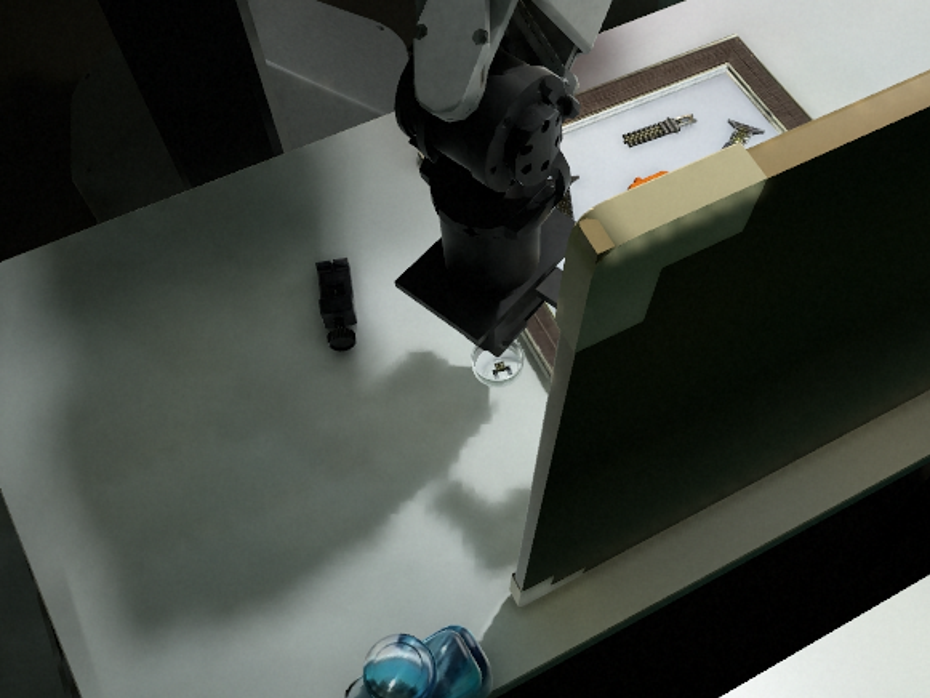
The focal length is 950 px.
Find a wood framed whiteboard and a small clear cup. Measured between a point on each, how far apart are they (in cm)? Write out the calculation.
Wood framed whiteboard: pixel (868, 208), depth ≈ 28.0 cm
Small clear cup: pixel (514, 351), depth ≈ 68.8 cm
Offset across the image ≈ 10.7 cm
Depth offset = 68.8 - 28.0 = 40.8 cm
Distance = sqrt(offset across the image^2 + depth offset^2) = sqrt(10.7^2 + 40.8^2) = 42.2 cm
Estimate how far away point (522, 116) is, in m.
0.439
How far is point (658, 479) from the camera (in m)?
0.470
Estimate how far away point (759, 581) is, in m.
1.364
